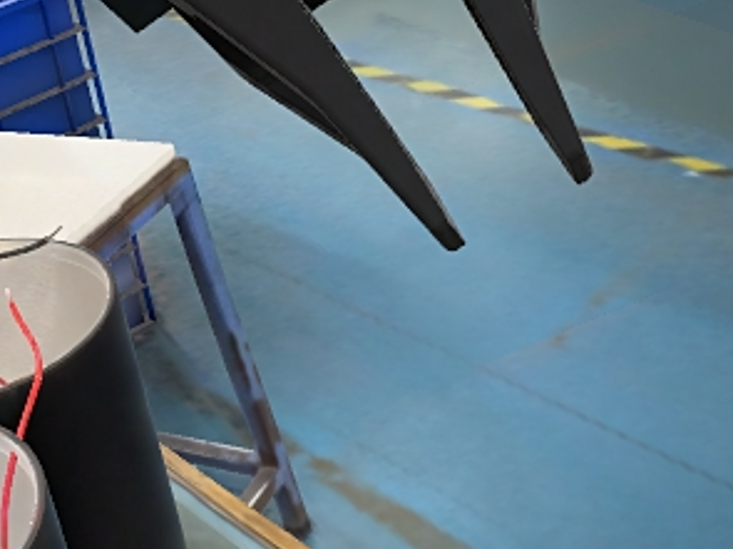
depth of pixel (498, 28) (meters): 0.234
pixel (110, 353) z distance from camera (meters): 0.377
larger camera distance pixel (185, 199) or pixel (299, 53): pixel (185, 199)
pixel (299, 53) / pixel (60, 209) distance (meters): 1.115
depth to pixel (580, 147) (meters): 0.235
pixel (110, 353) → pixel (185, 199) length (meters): 1.062
